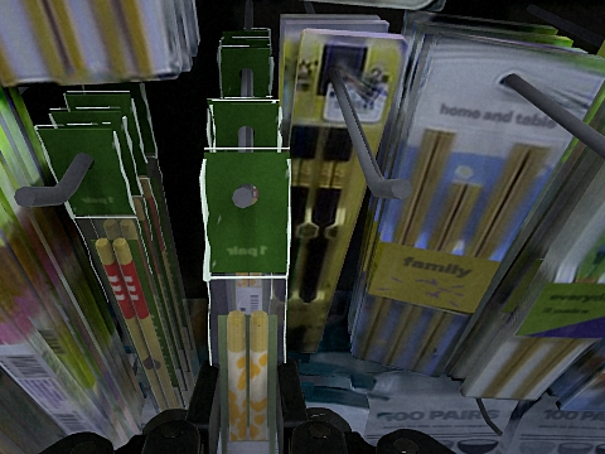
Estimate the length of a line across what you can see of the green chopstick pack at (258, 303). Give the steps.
Physical size: about 2.4 cm
Edges: (209, 303), (285, 303)
Apparent size = 285 - 209 = 76 px
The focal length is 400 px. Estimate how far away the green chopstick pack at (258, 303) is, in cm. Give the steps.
Distance = focal length * physical size / apparent size = 400 * 2.4 / 76 = 12.6 cm
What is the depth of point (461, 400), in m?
0.45
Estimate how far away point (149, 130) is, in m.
0.18
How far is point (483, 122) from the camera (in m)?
0.20
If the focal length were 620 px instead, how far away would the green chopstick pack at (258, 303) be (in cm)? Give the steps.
Distance = focal length * physical size / apparent size = 620 * 2.4 / 76 = 19.6 cm
